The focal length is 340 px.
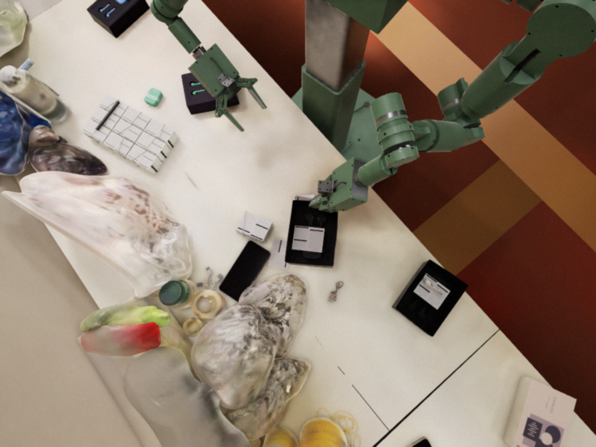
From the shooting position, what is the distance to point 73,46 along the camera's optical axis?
3.896 ft

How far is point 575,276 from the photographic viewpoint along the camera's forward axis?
5.569 ft

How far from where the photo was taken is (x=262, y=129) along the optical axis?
1102mm

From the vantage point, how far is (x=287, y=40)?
2.035 metres

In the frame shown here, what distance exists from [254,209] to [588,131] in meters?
1.967

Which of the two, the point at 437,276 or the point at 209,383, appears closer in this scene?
the point at 209,383

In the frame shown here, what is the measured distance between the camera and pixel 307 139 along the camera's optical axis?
109.0 centimetres

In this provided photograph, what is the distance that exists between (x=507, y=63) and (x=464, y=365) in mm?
761

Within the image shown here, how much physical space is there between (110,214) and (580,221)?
213.3cm

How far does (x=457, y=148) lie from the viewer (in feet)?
2.345

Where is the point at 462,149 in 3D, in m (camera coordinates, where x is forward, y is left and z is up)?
(1.858, -0.900, 0.406)

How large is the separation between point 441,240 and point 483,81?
49.35 inches

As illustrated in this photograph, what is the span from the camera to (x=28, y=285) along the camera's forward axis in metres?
0.799

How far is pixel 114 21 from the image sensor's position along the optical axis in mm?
1150

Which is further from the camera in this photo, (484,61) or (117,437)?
(484,61)

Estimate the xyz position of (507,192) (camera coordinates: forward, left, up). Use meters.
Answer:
(1.798, -1.112, 0.162)

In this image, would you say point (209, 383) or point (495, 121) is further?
point (495, 121)
